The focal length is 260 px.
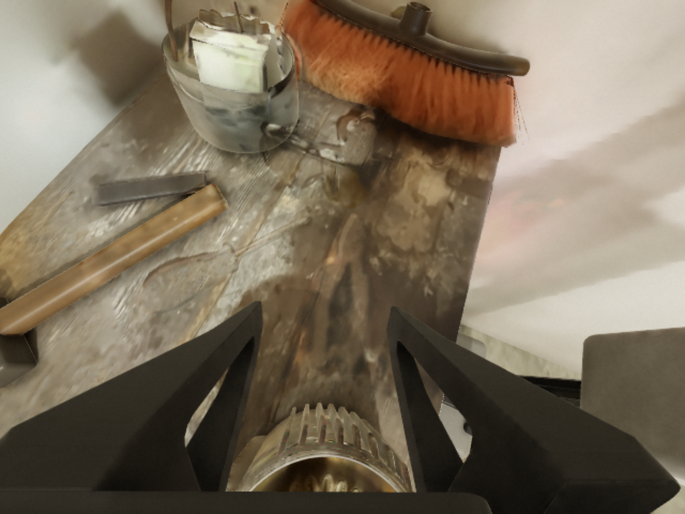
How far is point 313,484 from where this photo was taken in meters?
0.173

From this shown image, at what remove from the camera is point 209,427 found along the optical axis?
81mm

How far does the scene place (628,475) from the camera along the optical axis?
0.040 meters

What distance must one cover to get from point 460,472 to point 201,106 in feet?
1.221

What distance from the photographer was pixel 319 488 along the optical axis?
0.171 metres

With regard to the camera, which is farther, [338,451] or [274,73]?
[274,73]

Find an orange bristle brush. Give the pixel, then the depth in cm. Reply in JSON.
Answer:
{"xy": [362, 40], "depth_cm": 35.3}

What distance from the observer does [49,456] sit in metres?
0.033

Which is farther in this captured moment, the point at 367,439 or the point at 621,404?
the point at 621,404

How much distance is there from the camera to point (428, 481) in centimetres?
8.0

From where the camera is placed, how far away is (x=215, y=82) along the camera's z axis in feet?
0.898

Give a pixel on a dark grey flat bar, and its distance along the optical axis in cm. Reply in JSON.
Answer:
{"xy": [103, 199], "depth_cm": 31.5}

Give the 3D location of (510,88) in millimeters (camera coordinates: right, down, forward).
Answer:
(212, -216, 349)

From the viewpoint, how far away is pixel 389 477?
0.520 ft

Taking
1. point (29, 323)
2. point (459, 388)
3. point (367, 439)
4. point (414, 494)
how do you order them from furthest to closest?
point (29, 323), point (367, 439), point (459, 388), point (414, 494)

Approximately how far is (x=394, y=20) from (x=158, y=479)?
0.474m

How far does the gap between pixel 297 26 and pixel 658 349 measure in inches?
24.89

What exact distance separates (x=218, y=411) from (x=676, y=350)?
50.5 centimetres

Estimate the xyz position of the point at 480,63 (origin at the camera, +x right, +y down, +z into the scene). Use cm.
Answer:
(16.9, -24.1, 33.8)
